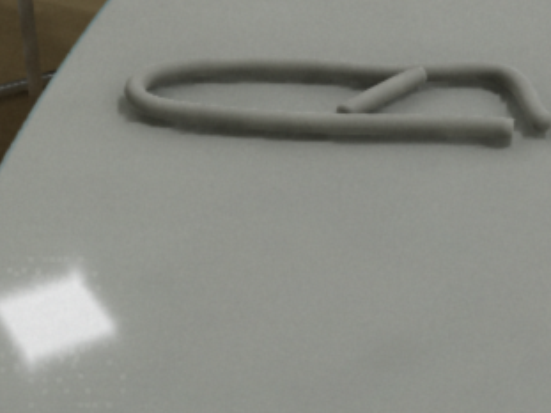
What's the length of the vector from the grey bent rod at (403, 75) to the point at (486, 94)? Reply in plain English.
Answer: I'd say 0.021 m.
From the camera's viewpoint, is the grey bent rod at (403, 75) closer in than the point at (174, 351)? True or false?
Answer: False
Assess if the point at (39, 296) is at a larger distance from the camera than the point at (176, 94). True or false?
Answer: False
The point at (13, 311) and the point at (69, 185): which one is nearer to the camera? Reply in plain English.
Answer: The closer one is the point at (13, 311).
